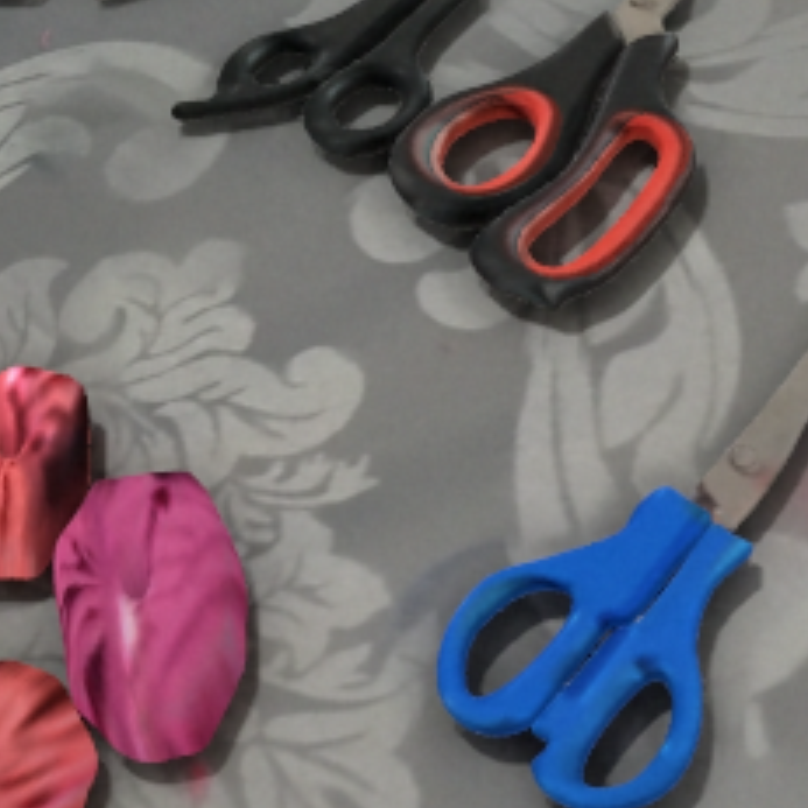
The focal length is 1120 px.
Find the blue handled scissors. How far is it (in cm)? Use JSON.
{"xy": [599, 690], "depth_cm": 20.5}
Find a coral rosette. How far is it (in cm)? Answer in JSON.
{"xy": [15, 522], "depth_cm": 22.0}
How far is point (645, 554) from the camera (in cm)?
21.9
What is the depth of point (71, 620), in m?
0.21
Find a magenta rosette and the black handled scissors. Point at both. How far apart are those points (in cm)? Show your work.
Magenta rosette: pixel (145, 547), depth ≈ 21.7 cm
Black handled scissors: pixel (400, 33), depth ≈ 29.3 cm
Offset in the image plane ≈ 14.0 cm
Depth offset = 29.3 − 21.7 = 7.6 cm
Total distance = √(offset in the image plane² + depth offset²) = √(14.0² + 7.6²) = 15.9 cm
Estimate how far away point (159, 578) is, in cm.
21.4
